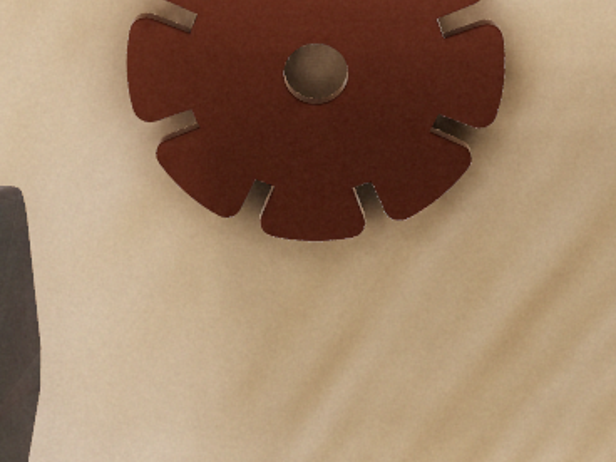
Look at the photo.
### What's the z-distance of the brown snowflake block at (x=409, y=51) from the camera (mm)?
About 121 millimetres.

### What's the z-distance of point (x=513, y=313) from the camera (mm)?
About 136 millimetres.

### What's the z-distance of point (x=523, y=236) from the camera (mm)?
About 132 millimetres.

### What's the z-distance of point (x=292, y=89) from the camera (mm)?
About 124 millimetres.

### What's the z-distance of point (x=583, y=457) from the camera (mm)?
About 144 millimetres.

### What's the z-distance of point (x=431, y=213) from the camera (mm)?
About 131 millimetres.

